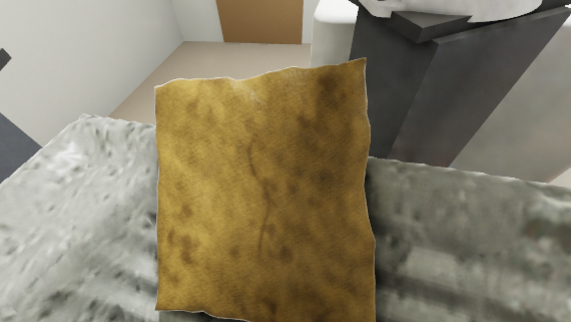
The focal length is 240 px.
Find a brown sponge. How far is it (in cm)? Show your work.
Pixel: (294, 184)
Opposite edges: (157, 203), (366, 201)
Apparent size = sqrt((366 - 157)**2 + (203 - 201)**2) = 209 px
Real size ~ 11.1 cm
Distance = focal length * real size / apparent size = 240 * 11.1 / 209 = 12.7 cm
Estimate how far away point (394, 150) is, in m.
0.327
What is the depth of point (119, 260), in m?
0.149
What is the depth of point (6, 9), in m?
1.231
